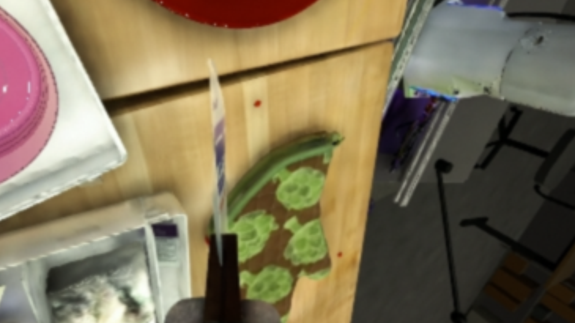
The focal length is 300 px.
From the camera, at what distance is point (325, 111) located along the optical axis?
0.357 meters

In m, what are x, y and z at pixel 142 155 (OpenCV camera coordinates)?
(-0.132, -0.006, 0.245)

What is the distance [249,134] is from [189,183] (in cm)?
7.9

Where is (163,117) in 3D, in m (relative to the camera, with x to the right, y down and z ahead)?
(-0.111, -0.039, 0.240)

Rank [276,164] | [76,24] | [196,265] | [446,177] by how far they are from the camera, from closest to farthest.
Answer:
1. [76,24]
2. [276,164]
3. [196,265]
4. [446,177]

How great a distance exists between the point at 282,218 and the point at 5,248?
0.857 feet

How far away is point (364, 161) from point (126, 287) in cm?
33.2

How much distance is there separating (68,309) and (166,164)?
14.8cm

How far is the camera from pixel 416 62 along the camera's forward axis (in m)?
0.542

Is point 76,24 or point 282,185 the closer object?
point 76,24

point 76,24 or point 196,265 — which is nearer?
point 76,24

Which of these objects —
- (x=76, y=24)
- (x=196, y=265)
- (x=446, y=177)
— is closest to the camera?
(x=76, y=24)

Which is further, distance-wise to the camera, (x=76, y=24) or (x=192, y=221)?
(x=192, y=221)

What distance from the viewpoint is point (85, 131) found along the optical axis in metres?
0.204

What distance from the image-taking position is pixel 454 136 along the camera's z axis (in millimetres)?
909

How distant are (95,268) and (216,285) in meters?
0.218

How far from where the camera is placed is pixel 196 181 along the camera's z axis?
0.295m

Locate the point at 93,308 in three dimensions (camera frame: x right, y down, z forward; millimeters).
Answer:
(-180, 132, 258)

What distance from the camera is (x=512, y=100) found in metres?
0.490

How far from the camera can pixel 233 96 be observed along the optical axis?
27.4cm

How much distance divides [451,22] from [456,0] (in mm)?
84

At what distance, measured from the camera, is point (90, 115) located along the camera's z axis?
0.200 meters

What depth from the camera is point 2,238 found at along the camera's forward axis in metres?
0.199
